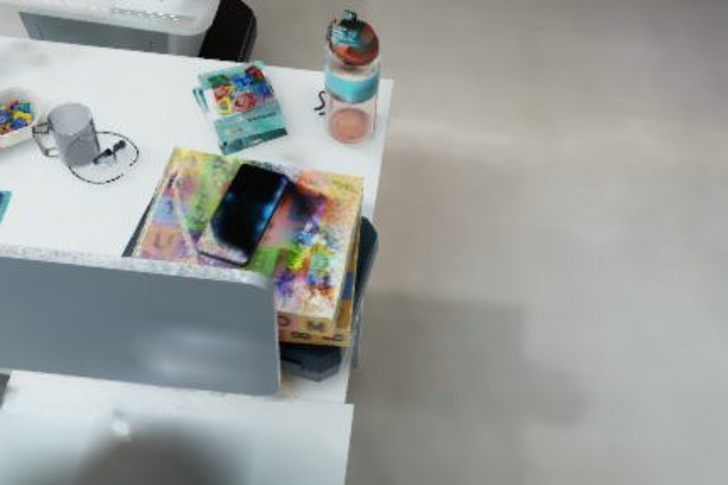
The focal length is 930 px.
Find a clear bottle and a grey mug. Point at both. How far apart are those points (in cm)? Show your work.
Clear bottle: at (347, 80), depth ≈ 161.8 cm
Grey mug: at (73, 129), depth ≈ 170.2 cm
Difference across the image ≈ 51.2 cm
Depth difference = 170.2 - 161.8 = 8.4 cm
Distance = √(difference across the image² + depth difference²) = √(51.2² + 8.4²) = 51.9 cm
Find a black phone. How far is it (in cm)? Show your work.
Location: (240, 208)
Edge pixels: (219, 203), (266, 226)
Apparent size = √((266 - 219)² + (226 - 203)²) = 52 px
Actual size ≈ 8.3 cm
Distance = focal length × actual size / apparent size = 930 × 8.3 / 52 = 148.4 cm
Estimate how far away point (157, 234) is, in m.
1.381
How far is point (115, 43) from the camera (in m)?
2.255
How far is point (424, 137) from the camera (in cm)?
276.6
